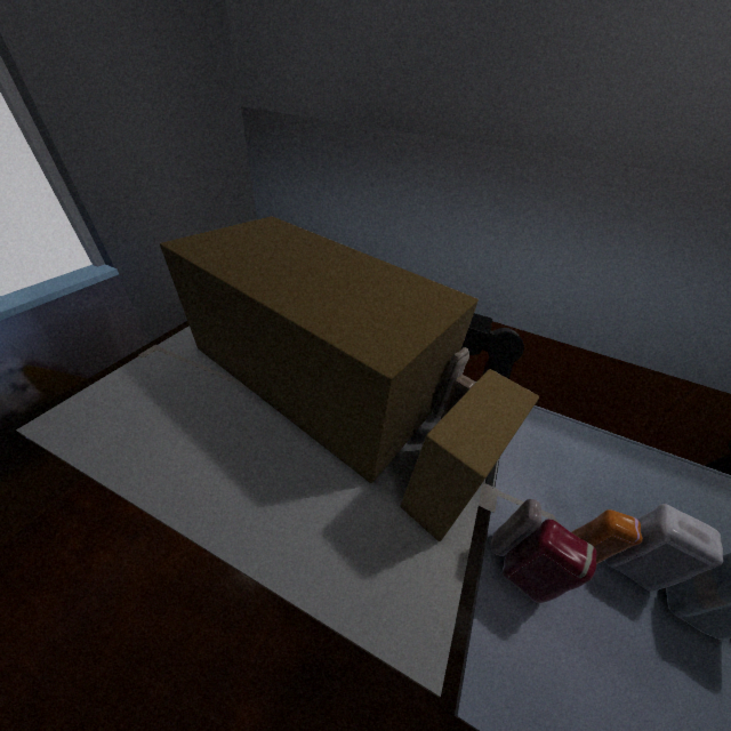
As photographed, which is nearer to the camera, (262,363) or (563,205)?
(262,363)

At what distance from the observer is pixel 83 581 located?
1502mm

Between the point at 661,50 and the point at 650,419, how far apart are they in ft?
6.15

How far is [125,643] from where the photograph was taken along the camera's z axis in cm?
135.7

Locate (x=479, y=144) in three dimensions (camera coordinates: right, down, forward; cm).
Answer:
(56.5, -110.0, 154.2)

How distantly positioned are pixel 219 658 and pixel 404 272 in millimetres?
1777

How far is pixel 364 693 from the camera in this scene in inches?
51.43

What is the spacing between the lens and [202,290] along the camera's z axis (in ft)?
2.10

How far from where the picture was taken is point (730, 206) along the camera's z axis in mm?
1304

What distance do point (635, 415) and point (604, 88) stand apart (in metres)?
1.81

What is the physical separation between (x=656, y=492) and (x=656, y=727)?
1.289ft

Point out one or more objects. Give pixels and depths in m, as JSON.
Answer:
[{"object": "small carton", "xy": [452, 463], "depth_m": 0.413}, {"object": "large carton", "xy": [302, 300], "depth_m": 0.538}, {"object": "box", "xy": [503, 540], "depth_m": 0.495}]

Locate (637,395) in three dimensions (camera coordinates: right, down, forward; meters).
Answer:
(1.696, 0.188, 1.929)

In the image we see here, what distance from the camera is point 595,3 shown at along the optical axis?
115.5 cm

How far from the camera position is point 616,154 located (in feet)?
4.46

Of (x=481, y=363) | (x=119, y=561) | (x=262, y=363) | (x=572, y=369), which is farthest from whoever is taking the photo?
(x=481, y=363)

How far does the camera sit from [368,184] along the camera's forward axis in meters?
1.88

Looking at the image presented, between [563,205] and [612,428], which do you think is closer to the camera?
[563,205]
